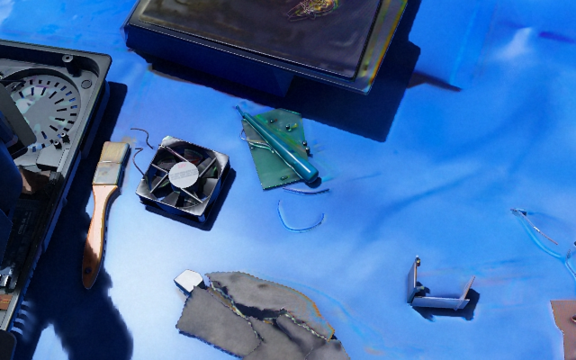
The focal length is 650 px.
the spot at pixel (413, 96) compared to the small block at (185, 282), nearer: the small block at (185, 282)
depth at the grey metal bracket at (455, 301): 643 millimeters
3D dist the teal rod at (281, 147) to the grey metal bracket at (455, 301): 252 millimeters
